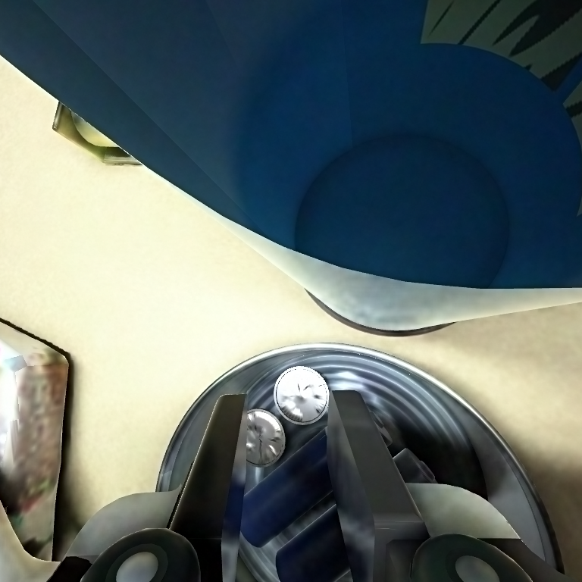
the coin at (296, 392) ahead of fingertips along the approach axis: 2.7 cm
the surface at (533, 182) ahead of fingertips along the approach axis: 1.7 cm
the surface at (20, 226) ahead of fingertips along the approach axis: 8.9 cm
